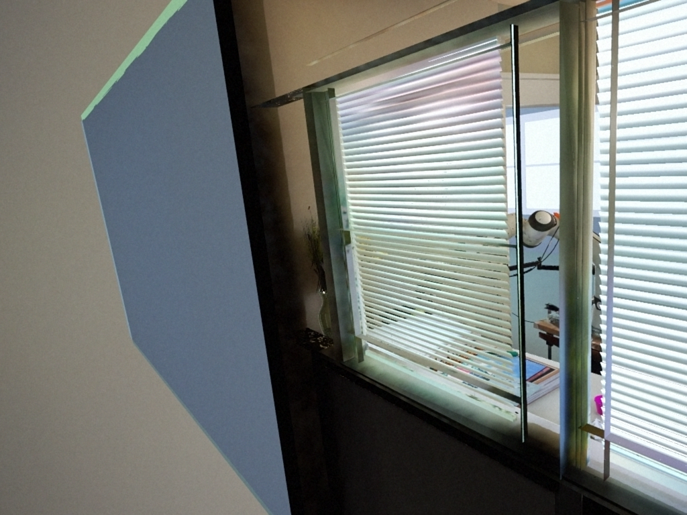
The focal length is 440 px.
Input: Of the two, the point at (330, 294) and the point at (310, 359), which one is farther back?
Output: the point at (310, 359)
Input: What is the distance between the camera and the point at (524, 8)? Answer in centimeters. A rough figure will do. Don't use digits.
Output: seventy-six centimetres
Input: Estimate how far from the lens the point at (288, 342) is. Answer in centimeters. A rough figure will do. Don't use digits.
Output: one hundred eighty-one centimetres
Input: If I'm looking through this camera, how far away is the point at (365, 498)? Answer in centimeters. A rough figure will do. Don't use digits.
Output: one hundred seventy-seven centimetres
